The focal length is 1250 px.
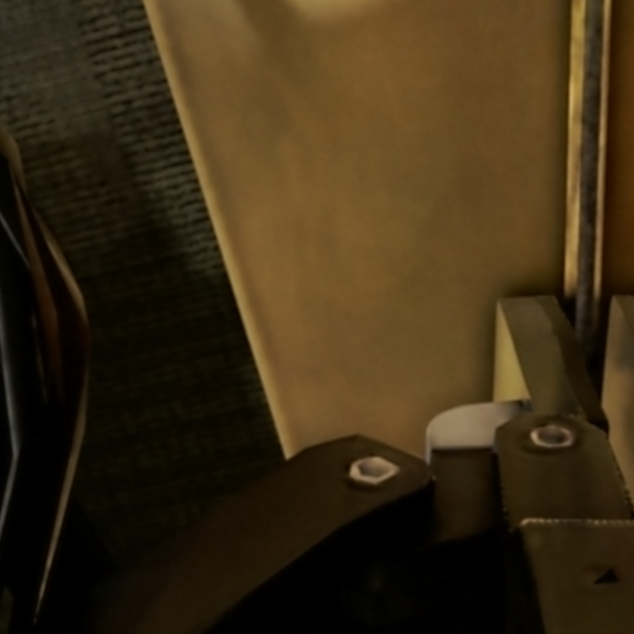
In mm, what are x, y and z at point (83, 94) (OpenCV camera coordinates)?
(-174, -166, 935)

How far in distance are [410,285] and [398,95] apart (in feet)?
0.08

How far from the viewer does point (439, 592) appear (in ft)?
0.40

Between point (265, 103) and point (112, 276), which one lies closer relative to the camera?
point (265, 103)

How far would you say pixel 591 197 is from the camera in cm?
15.6

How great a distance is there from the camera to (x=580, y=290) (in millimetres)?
161

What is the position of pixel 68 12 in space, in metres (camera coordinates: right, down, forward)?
(-0.180, -0.221, 0.912)

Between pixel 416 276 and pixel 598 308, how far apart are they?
0.079ft

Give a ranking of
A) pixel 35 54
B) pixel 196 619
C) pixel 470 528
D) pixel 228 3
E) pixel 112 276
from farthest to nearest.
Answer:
pixel 112 276, pixel 35 54, pixel 228 3, pixel 470 528, pixel 196 619

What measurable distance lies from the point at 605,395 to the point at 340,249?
0.04 m

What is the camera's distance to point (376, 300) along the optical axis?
0.548ft

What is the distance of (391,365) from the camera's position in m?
0.17

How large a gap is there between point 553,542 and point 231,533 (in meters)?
0.03

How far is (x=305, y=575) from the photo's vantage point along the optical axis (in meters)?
0.11

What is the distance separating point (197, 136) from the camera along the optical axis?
0.16 metres

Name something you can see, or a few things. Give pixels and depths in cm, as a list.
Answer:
- small metal hex key [582, 253]: 15.9 cm

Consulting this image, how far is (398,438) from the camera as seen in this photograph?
0.17 meters
